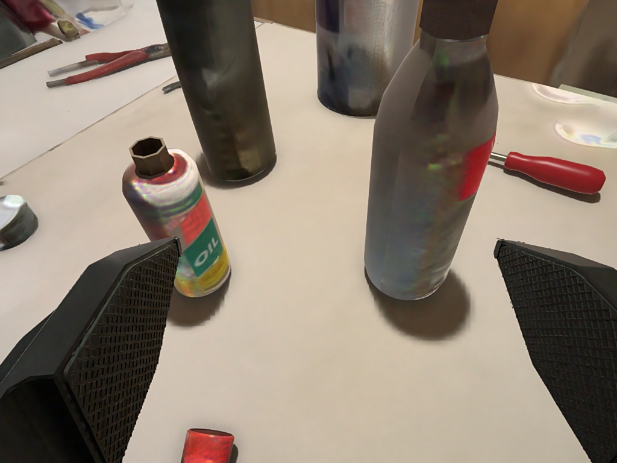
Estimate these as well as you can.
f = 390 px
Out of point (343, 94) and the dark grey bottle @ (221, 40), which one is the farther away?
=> point (343, 94)
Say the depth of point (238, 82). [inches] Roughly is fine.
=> 12 inches
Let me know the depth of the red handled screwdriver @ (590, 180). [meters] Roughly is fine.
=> 0.33 meters
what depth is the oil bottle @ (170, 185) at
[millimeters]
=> 218 millimeters
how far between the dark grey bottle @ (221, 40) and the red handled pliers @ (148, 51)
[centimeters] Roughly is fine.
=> 35 centimeters
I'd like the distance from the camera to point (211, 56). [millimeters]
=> 295 millimeters
